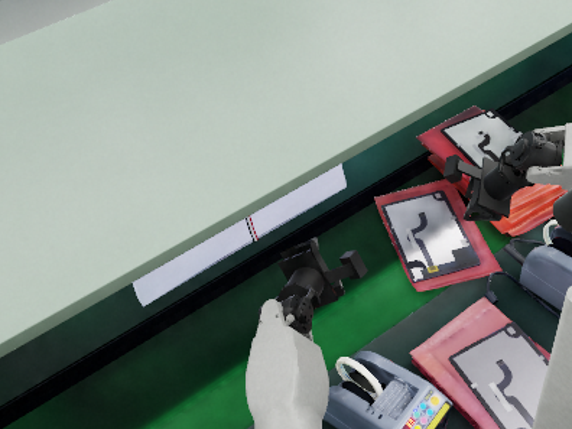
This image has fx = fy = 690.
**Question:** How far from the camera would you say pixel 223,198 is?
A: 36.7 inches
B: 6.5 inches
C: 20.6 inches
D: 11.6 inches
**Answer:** A

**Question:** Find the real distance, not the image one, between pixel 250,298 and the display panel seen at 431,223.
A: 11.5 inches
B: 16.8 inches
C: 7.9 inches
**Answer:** B

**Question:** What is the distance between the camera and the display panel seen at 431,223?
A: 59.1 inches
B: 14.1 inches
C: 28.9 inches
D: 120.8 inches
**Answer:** A

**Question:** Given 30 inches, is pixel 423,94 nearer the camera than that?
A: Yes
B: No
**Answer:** B

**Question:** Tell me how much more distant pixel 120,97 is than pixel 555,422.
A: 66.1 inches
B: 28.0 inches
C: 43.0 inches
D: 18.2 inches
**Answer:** D

